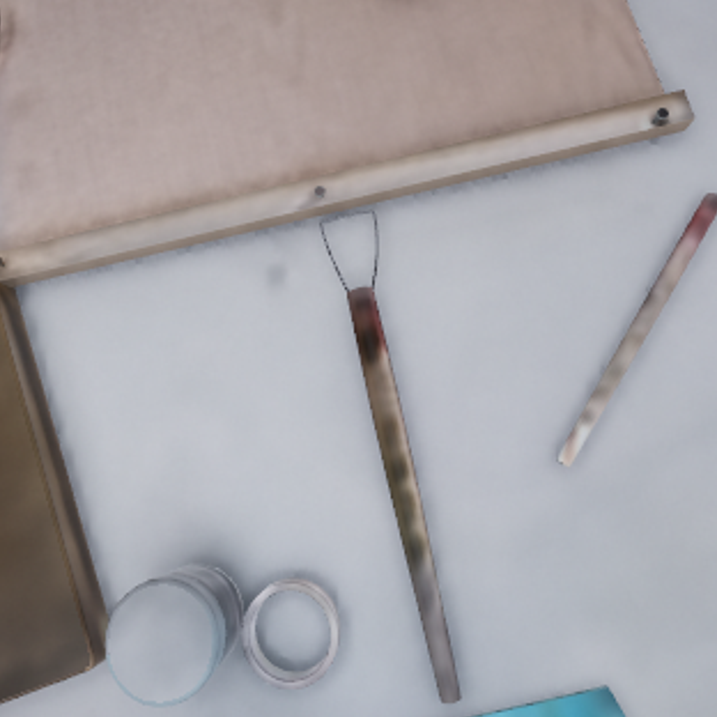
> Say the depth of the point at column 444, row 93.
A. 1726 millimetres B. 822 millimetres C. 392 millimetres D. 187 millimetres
C
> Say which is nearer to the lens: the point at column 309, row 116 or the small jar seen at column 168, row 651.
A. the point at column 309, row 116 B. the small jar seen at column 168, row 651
B
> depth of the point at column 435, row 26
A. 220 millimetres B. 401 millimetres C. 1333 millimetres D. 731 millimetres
B
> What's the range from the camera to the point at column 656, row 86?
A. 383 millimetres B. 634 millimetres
A
